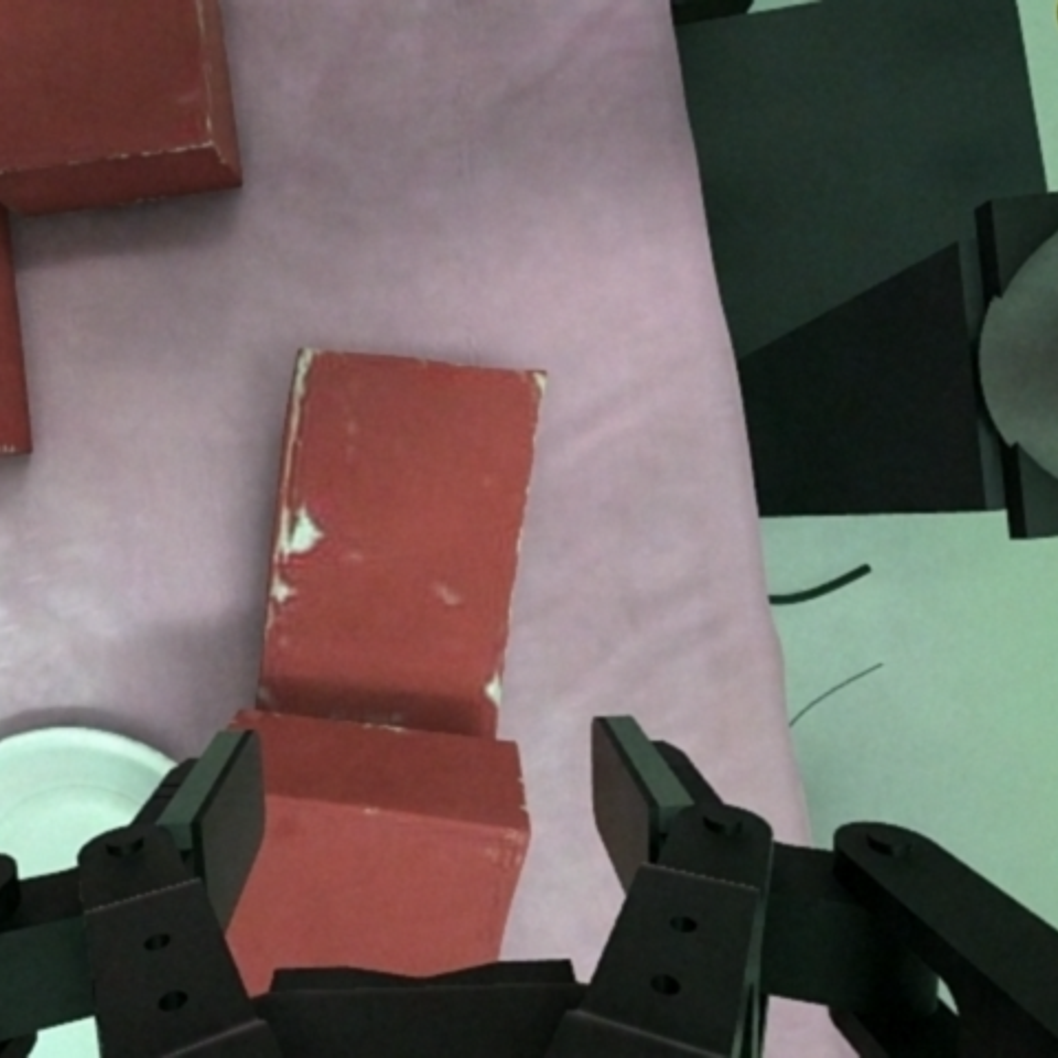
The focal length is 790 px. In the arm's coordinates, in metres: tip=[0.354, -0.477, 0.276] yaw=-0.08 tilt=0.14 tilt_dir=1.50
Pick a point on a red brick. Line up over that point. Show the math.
Red brick: pixel (397, 620)
Going straight down, the gripper lands at: (430, 629)
Error right in the image ≈ -0.014 m
Error up in the image ≈ 0.004 m
Image right, in the arm's axes = (cos(yaw), sin(yaw)) = (cos(-0.08), sin(-0.08)) = (0.997, -0.080)
Image up, in the arm's axes = (-sin(yaw), cos(yaw)) = (0.080, 0.997)
Move = error right × image right + error up × image up = -0.014 × (0.997, -0.080) + 0.004 × (0.080, 0.997) = (-0.014, 0.005) m
Goal = tip + move = (0.354, -0.477) + (-0.014, 0.005) = (0.340, -0.472) m
Length of the move = √((-0.014)² + 0.005²) = 0.015 m
Lined up already (within 0.02 m)? 0.015 < 0.02, so yes
